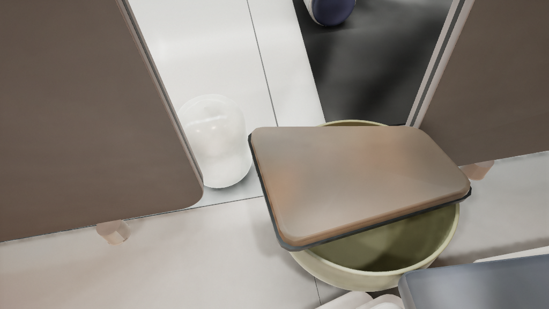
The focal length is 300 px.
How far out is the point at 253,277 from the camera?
28.9cm

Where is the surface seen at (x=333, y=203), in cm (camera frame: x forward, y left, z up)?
(20.7, -4.0, -3.3)

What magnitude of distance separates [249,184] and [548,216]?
31.3 centimetres

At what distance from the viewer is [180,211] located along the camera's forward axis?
0.340 meters

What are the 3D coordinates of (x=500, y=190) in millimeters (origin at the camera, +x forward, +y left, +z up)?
(331, -246, -39)

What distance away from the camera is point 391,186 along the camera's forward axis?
215mm

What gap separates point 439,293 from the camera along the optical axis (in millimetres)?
181

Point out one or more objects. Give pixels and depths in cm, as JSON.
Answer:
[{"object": "brown tray", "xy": [297, 183], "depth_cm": 21.8}]

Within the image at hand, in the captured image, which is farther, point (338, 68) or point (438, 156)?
point (338, 68)

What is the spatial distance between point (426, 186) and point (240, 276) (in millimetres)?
184

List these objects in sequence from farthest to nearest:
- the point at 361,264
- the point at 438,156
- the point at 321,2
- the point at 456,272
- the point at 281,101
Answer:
1. the point at 321,2
2. the point at 281,101
3. the point at 361,264
4. the point at 438,156
5. the point at 456,272

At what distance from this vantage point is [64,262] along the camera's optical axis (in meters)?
0.310

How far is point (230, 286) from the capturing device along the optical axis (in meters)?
0.285

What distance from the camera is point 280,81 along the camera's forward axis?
476mm

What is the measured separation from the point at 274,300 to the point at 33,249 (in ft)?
0.855

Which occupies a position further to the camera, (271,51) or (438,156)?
(271,51)

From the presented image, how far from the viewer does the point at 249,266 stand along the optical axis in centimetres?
29.6

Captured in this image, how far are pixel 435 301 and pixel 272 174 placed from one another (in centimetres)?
12.8
